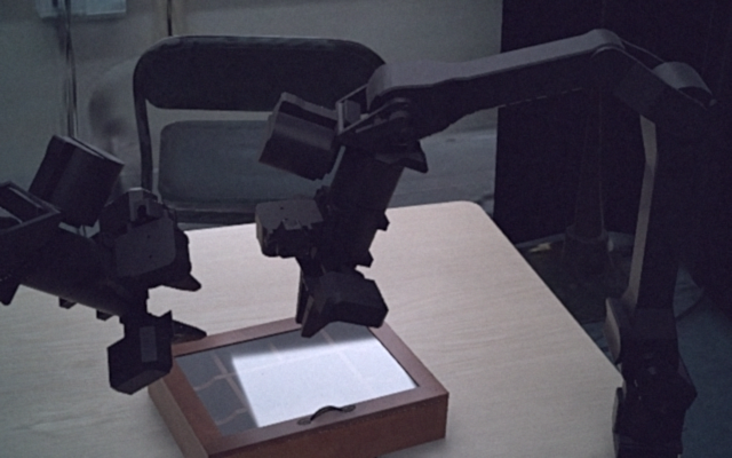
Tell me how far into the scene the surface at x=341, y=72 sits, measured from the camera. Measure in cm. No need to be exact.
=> approximately 218 cm
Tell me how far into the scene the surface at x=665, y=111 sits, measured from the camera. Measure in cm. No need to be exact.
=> approximately 114 cm
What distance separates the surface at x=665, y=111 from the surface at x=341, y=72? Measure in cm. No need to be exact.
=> approximately 110 cm
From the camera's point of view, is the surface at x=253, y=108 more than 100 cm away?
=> yes
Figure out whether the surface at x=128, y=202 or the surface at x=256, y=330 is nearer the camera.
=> the surface at x=128, y=202
